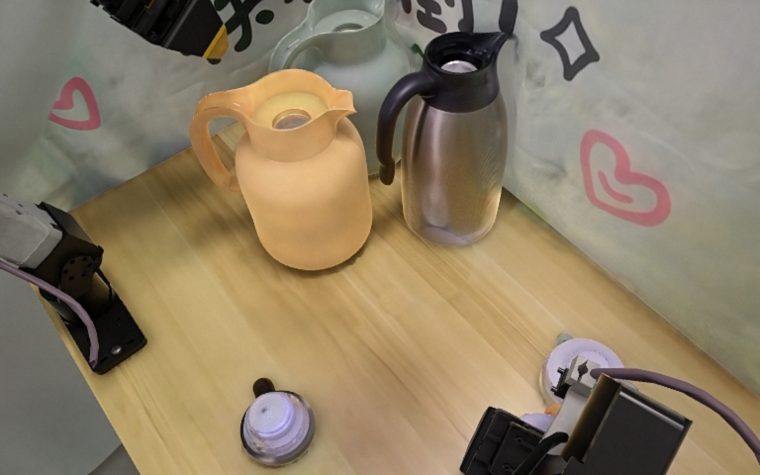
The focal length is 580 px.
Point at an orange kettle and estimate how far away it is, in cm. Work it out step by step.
Position in the image: (323, 228)
Opposite edges: (258, 80), (323, 270)
Span in the image = √((323 - 258)² + (270 - 80)²) = 201 px
Actual span ≈ 24.4 cm
Depth = focal length × actual span / span in the image = 580 × 24.4 / 201 = 70.4 cm
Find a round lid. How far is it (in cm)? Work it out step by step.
Position in the image: (286, 437)
Opposite edges: (266, 463), (290, 392)
Span in the image = √((290 - 266)² + (463 - 392)²) = 75 px
Actual span ≈ 7.7 cm
Depth = focal length × actual span / span in the image = 580 × 7.7 / 75 = 59.5 cm
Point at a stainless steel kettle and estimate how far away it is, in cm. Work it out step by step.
Position in the image: (472, 159)
Opposite edges: (375, 138), (507, 139)
Span in the image = √((507 - 375)² + (139 - 138)²) = 132 px
Actual span ≈ 15.4 cm
Depth = focal length × actual span / span in the image = 580 × 15.4 / 132 = 67.7 cm
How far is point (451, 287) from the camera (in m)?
0.75
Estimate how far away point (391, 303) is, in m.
0.74
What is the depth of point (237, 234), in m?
0.82
